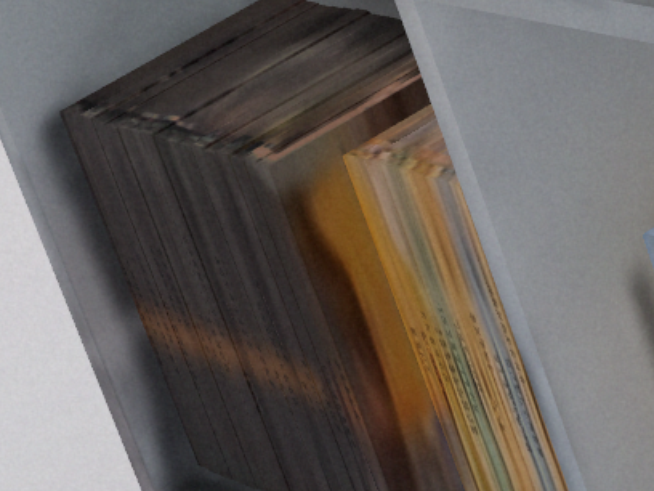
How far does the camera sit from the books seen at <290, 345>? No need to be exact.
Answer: roughly 2.1 meters
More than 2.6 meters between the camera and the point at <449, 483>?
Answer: no
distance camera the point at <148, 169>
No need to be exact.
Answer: roughly 2.1 meters
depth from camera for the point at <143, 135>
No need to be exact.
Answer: roughly 2.1 meters
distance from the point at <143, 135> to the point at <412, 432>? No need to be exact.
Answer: roughly 0.2 meters
